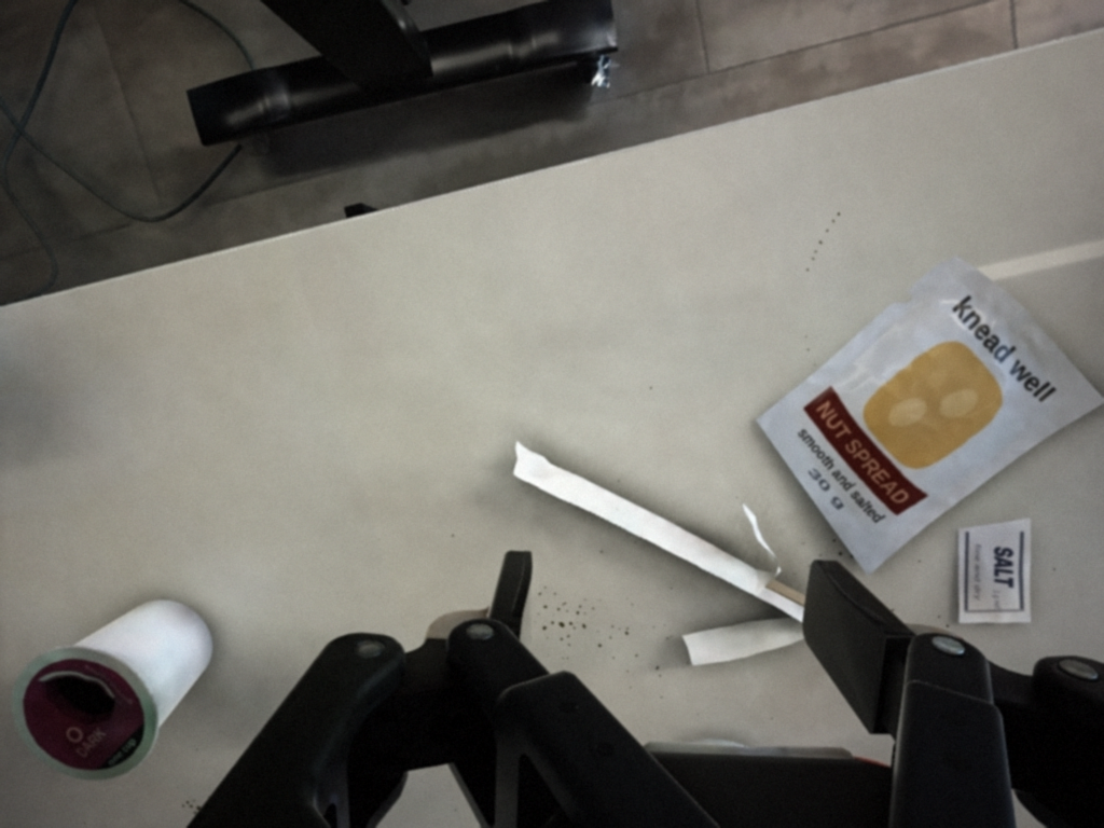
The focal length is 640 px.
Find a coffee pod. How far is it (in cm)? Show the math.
Position in the image: (151, 648)
Opposite edges: (91, 635), (148, 754)
Span in the image = √((148 − 91)² + (754 − 635)²) = 132 px
Real span ≈ 4.5 cm
Distance = focal length × real span / span in the image = 640 × 4.5 / 132 = 21.8 cm
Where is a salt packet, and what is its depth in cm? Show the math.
Position in the image: (1001, 594)
Opposite edges: (994, 523), (994, 622)
Span in the image = 622 − 523 = 99 px
Real span ≈ 3.9 cm
Distance = focal length × real span / span in the image = 640 × 3.9 / 99 = 25.2 cm
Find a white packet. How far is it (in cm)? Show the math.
Position in the image: (949, 408)
Opposite edges: (806, 490), (1036, 322)
Span in the image = √((1036 − 806)² + (490 − 322)²) = 285 px
Real span ≈ 9.6 cm
Distance = focal length × real span / span in the image = 640 × 9.6 / 285 = 21.6 cm
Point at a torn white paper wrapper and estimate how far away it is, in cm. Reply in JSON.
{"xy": [708, 639], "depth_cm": 24.1}
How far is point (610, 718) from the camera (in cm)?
8.5
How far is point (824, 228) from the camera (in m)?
0.217
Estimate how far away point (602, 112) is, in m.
1.012
